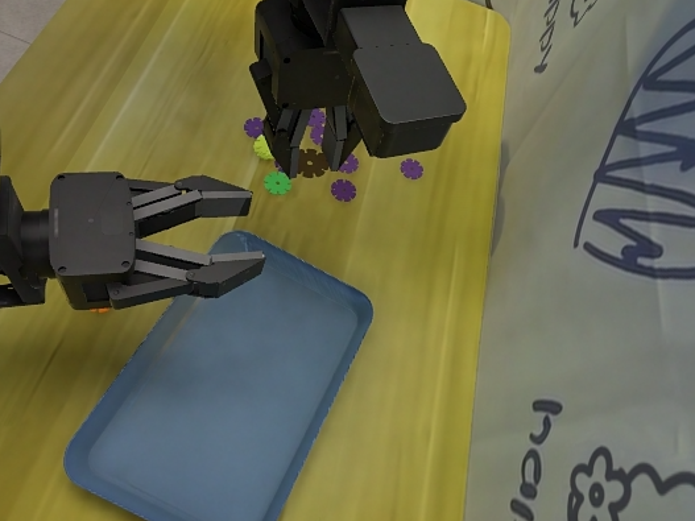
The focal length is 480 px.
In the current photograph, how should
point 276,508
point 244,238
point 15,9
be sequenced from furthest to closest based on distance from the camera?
point 15,9, point 244,238, point 276,508

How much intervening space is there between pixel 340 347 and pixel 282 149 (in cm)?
23.4

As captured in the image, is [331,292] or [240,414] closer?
[240,414]

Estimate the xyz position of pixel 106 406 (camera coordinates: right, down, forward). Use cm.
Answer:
(-20.9, 12.7, 42.7)

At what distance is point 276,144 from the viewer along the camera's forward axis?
36.3 centimetres

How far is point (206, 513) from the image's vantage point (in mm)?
429

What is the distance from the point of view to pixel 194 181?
14.65 inches

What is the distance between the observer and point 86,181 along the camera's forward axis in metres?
0.331

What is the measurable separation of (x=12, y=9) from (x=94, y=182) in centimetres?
160.9

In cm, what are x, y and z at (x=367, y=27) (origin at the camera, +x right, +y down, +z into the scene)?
(1.0, -11.6, 23.7)

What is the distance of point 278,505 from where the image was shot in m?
0.416

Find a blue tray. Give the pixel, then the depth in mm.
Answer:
(243,438), 459 mm

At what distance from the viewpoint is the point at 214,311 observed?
50.3 cm

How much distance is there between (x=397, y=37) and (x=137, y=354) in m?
0.353

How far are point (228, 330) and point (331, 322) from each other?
10.8 cm

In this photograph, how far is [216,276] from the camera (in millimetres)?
340

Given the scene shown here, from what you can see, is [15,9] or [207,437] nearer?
[207,437]

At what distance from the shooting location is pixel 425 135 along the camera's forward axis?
232 mm
